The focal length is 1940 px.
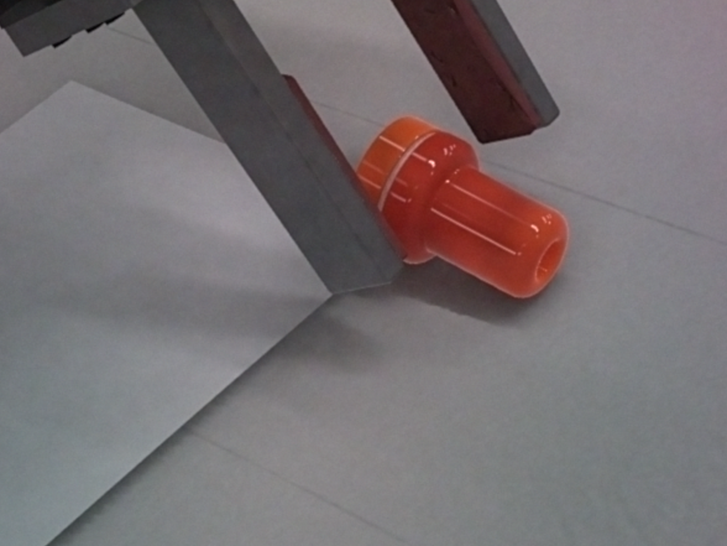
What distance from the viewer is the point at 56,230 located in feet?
1.317

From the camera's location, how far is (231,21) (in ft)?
1.086

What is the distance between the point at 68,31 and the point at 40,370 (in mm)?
76

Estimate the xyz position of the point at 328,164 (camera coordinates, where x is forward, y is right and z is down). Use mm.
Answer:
(340, -6, -19)

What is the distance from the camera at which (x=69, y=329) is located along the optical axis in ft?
1.234

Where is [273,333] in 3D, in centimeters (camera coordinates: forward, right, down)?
(36.4, -1.7, 1.1)

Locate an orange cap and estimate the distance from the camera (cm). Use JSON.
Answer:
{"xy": [382, 146], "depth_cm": 36.2}

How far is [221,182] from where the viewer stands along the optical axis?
405 millimetres

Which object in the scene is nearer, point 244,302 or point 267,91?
point 267,91

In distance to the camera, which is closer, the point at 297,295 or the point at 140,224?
the point at 297,295

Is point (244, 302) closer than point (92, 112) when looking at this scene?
Yes

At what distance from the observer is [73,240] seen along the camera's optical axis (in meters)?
0.398

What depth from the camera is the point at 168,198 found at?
0.403 meters

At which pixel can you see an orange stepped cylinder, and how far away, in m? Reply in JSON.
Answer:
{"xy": [469, 209], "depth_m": 0.357}

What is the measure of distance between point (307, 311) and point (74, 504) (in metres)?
0.059

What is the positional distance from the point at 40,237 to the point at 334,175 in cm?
8.7

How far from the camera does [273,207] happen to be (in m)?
0.352

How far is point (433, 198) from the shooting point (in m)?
0.360

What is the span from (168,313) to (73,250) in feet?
0.105
